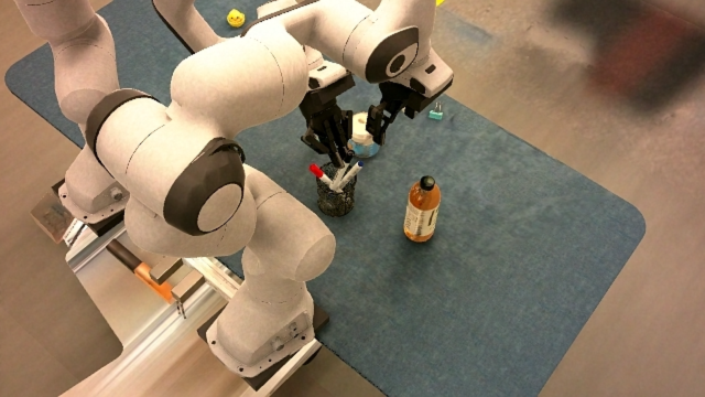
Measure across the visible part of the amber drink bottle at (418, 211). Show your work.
True size ~ 6.5 cm
Edge pixels: (406, 209), (437, 215)
Size in the image = sqrt((437 - 406)**2 + (215 - 209)**2) = 32 px
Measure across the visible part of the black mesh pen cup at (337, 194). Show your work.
True size ~ 7.9 cm
Edge pixels: (318, 196), (354, 194)
Size in the image = sqrt((354 - 318)**2 + (196 - 194)**2) = 36 px
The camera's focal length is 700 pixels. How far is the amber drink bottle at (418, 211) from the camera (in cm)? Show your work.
Distance = focal length * true size / size in the image = 700 * 6.5 / 32 = 142.2 cm
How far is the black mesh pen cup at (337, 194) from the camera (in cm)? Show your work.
Distance = focal length * true size / size in the image = 700 * 7.9 / 36 = 153.6 cm
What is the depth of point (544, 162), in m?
1.685
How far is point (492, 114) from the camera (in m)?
2.771
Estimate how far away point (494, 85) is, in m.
2.862
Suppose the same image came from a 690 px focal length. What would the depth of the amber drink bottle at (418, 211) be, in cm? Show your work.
Distance = focal length * true size / size in the image = 690 * 6.5 / 32 = 140.2 cm
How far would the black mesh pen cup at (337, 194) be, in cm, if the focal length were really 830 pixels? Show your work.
Distance = focal length * true size / size in the image = 830 * 7.9 / 36 = 182.1 cm
